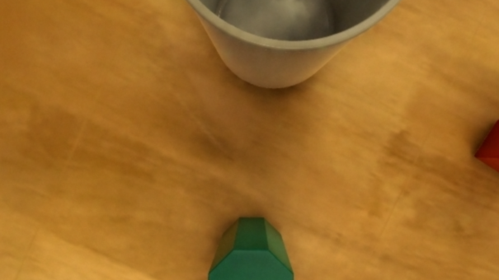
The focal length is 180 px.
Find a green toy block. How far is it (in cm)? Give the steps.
Pixel: (259, 254)
Edges: (208, 275), (293, 275)
Size in pixels = 293 - 208 = 85 px
Physical size ~ 3.7 cm
Depth = focal length * physical size / size in pixels = 180 * 3.7 / 85 = 7.8 cm
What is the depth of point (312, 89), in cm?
11.6
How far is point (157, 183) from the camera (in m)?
0.117
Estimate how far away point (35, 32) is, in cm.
11.5
